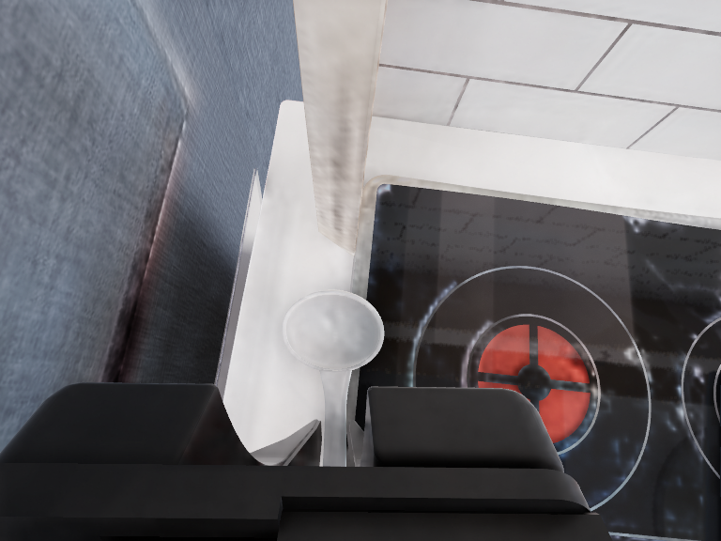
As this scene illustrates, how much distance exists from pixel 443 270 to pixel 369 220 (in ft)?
0.14

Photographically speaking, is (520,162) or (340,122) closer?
(340,122)

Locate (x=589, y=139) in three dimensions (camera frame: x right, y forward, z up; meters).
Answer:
(0.122, 0.221, 0.070)

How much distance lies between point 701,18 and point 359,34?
0.15 m

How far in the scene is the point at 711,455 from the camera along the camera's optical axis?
180 millimetres

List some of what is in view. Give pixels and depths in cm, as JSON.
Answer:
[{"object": "grey ladle", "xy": [341, 325], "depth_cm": 16.9}]

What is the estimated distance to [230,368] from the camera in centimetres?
18.1

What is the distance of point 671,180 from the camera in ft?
0.73

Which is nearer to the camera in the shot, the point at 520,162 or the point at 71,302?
the point at 71,302

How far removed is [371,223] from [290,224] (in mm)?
39

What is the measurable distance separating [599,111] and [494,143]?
0.162 ft

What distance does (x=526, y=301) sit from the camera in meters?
0.19

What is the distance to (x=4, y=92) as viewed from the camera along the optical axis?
14.4 cm

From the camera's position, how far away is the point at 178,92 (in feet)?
0.91

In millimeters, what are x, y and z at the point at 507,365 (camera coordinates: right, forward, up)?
(65, 185, -42)

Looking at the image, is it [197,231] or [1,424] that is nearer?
[1,424]

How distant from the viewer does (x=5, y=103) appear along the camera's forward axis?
0.475ft

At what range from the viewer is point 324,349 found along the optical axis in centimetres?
16.8
